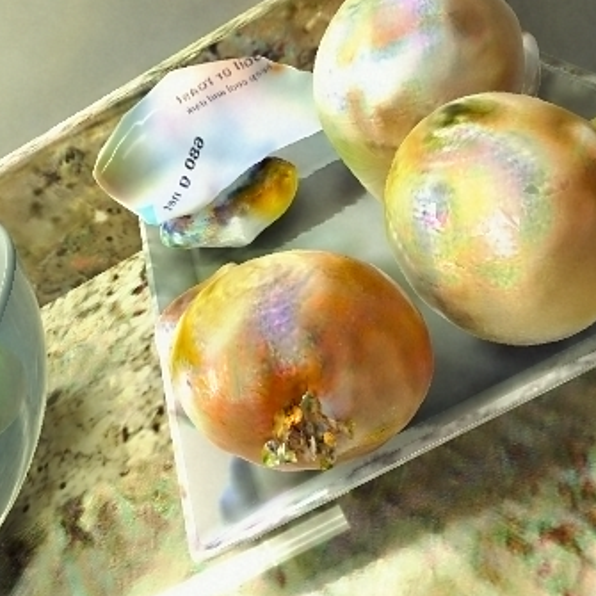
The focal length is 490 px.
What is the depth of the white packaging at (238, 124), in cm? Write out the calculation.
True span ≈ 12.2 cm
Opposite edges: (150, 223), (291, 66)
Apparent span = √((291 - 150)² + (223 - 66)²) = 211 px
Distance = focal length × true span / apparent span = 490 × 12.2 / 211 = 28.3 cm
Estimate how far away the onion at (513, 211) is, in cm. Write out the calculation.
True span ≈ 8.2 cm
Opposite edges: (513, 94), (513, 344)
Apparent span = 344 - 94 = 250 px
Distance = focal length × true span / apparent span = 490 × 8.2 / 250 = 16.1 cm
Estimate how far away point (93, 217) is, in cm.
36.7
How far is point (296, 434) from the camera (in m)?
0.14
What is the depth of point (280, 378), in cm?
14.6
